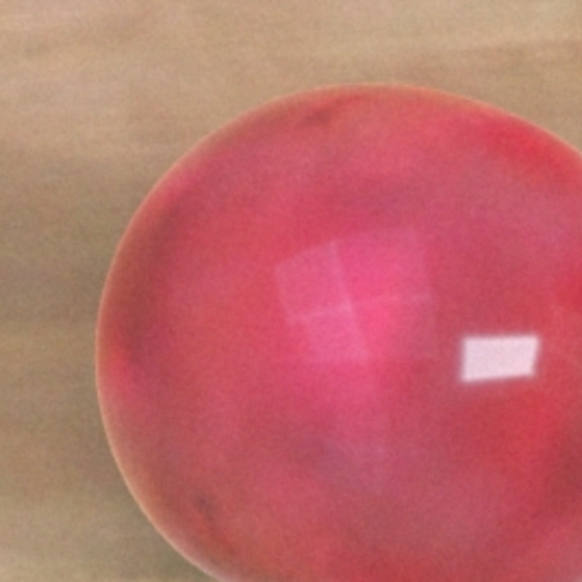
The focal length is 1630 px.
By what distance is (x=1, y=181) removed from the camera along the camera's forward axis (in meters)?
0.288

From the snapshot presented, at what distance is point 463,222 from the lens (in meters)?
0.190

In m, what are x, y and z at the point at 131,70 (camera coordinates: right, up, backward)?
(-0.030, 0.041, -0.304)

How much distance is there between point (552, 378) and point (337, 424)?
0.083 feet

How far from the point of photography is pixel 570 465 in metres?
0.191

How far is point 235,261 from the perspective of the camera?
7.55 inches

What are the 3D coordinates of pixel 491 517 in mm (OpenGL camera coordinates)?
(23, -26, -190)

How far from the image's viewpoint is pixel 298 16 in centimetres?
31.3

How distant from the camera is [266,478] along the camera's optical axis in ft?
0.625

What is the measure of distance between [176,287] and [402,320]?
0.029 metres

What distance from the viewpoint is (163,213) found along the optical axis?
8.07 inches

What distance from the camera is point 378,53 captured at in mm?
309

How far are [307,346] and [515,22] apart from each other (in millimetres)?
147
